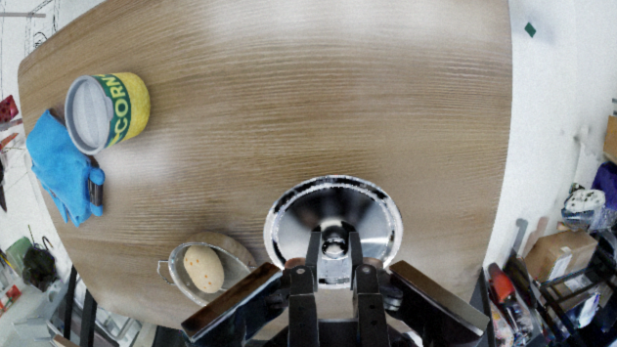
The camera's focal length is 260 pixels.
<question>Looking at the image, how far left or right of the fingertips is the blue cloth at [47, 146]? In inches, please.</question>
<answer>Left by 12.4 in</answer>
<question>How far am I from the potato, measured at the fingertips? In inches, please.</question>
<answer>5.5 in</answer>
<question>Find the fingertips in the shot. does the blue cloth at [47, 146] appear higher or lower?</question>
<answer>Higher</answer>
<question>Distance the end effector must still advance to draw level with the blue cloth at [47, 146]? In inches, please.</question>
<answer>0.8 in</answer>
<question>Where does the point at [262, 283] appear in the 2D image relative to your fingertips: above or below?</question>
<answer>Below</answer>
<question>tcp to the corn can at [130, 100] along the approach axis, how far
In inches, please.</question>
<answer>1.2 in</answer>
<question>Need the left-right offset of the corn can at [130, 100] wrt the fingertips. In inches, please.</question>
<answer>Left by 6.6 in</answer>
